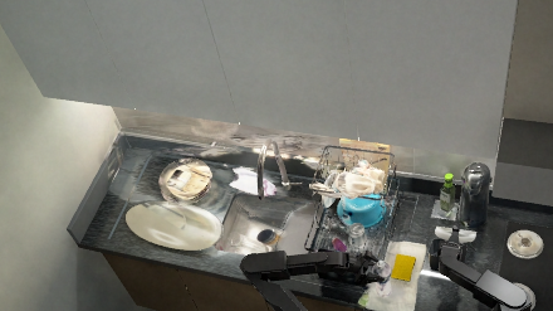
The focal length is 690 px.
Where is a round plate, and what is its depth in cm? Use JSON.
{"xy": [187, 192], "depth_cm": 322.7}
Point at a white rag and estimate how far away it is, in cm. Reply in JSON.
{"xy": [245, 184], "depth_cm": 323.6}
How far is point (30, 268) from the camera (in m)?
2.966
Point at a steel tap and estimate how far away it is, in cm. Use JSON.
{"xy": [272, 141], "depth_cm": 287.3}
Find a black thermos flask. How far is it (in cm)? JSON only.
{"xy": [471, 200], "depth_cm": 272.1}
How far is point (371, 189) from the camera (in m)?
2.688
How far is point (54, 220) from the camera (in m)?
3.077
